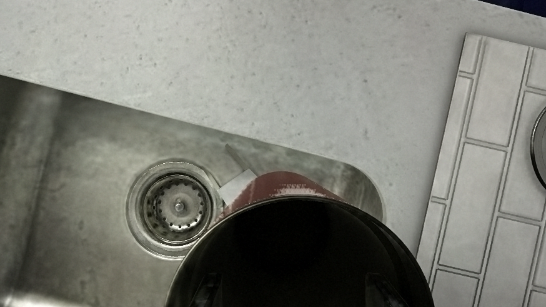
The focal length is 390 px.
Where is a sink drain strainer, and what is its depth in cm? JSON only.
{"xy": [169, 216], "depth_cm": 48.3}
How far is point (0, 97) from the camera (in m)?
0.406
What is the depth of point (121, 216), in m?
0.454
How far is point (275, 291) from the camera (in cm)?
22.8
